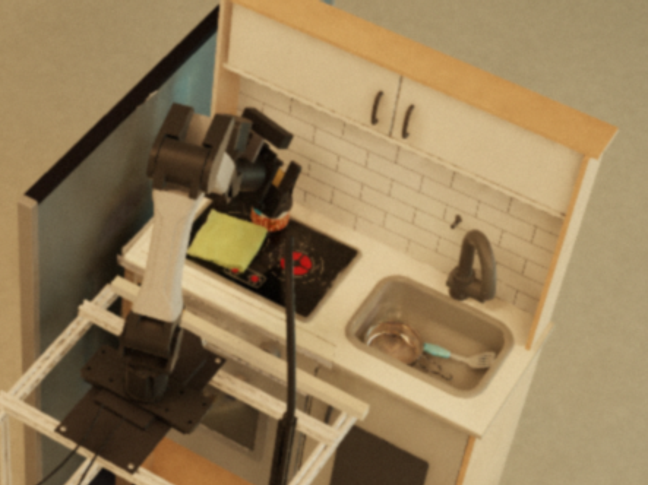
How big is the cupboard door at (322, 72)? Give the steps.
Real size ≈ 29.3 cm
Edges: (230, 32), (396, 105)
Size in pixels = √((396 − 230)² + (105 − 32)²) = 181 px
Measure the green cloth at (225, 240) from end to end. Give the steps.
Real size ≈ 10.9 cm
Edges: (197, 231), (257, 251)
Size in pixels = √((257 − 197)² + (251 − 231)²) = 63 px
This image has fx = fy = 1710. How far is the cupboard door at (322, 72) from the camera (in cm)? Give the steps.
Distance = focal length × real size ÷ size in pixels = 1710 × 29.3 ÷ 181 = 276.8 cm
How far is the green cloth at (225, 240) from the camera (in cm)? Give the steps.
Distance = focal length × real size ÷ size in pixels = 1710 × 10.9 ÷ 63 = 295.9 cm
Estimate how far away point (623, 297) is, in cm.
375.8
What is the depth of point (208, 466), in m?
3.203
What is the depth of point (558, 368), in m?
3.608
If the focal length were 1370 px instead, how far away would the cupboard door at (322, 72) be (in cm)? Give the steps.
Distance = focal length × real size ÷ size in pixels = 1370 × 29.3 ÷ 181 = 221.8 cm
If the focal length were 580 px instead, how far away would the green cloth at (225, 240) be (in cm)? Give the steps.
Distance = focal length × real size ÷ size in pixels = 580 × 10.9 ÷ 63 = 100.3 cm
